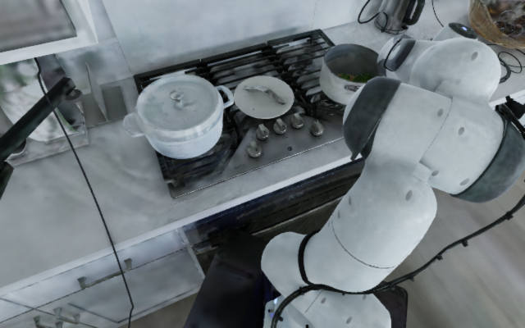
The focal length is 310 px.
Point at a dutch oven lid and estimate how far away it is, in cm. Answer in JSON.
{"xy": [187, 107], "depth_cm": 85.1}
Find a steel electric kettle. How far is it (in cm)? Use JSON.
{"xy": [397, 16], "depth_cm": 129.4}
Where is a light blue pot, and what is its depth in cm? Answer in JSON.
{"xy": [192, 146], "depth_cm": 83.4}
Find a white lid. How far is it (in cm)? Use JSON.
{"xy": [253, 93], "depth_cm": 103.8}
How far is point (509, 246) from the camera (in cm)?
180.5
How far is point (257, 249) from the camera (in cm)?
99.8
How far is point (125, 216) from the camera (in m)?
0.842
